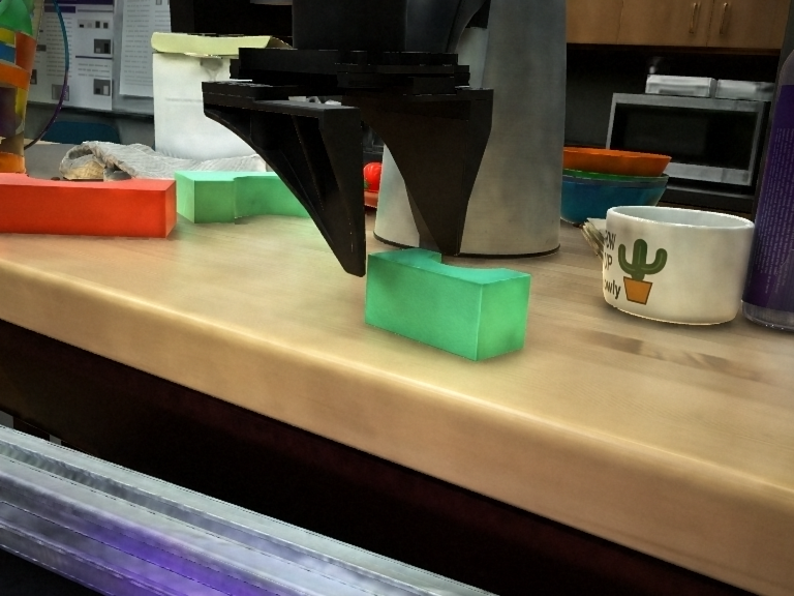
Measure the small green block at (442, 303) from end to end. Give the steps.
Actual size ≈ 8.2 cm
Opposite edges: (366, 285), (526, 323)
Size in pixels = √((526 - 366)² + (323 - 285)²) = 164 px
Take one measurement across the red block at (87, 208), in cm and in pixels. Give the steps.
Actual size ≈ 4.2 cm
Opposite edges: (87, 235), (88, 182)
Size in pixels = √((88 - 87)² + (235 - 182)²) = 53 px
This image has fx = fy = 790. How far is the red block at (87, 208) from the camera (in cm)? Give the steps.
Distance = focal length · actual size / size in pixels = 790 · 4.2 / 53 = 62.6 cm
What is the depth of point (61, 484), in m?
0.227
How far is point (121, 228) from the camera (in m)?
0.589
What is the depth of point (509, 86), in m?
0.564
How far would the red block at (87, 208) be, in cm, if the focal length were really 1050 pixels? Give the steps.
Distance = focal length · actual size / size in pixels = 1050 · 4.2 / 53 = 83.2 cm
